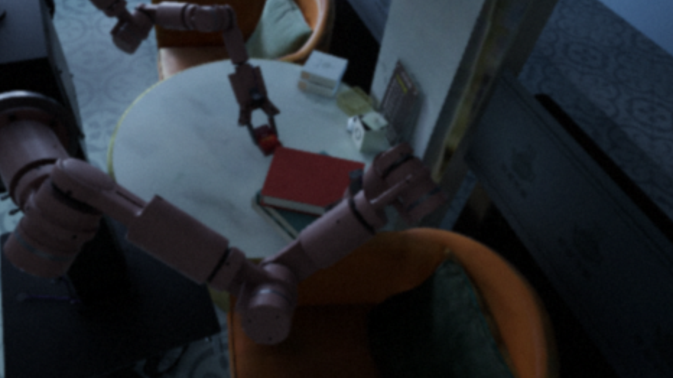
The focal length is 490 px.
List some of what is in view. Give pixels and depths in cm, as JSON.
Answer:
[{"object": "white box", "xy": [330, 77], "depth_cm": 151.9}]

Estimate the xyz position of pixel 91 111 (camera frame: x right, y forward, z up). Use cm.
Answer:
(-121.9, 238.7, 38.4)

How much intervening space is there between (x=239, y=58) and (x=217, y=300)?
0.962 m

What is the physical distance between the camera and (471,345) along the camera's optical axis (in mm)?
1146

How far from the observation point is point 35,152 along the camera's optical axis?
670 mm

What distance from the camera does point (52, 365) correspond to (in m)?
1.303

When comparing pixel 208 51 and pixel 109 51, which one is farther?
pixel 109 51

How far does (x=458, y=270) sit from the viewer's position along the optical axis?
1225 mm

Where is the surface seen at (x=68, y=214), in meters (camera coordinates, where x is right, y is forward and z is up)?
(-0.339, 0.605, -0.032)

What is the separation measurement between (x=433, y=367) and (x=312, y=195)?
52.2cm

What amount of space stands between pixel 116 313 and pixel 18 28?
0.901 meters

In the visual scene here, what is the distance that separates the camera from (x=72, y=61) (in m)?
2.615

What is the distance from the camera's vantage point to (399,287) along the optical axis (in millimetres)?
1405

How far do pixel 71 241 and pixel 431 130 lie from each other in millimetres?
917

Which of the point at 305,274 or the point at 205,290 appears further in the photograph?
the point at 205,290

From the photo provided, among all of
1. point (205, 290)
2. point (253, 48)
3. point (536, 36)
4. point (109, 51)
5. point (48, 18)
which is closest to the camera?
point (48, 18)

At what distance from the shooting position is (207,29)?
46.55 inches

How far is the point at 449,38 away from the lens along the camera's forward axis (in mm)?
1135
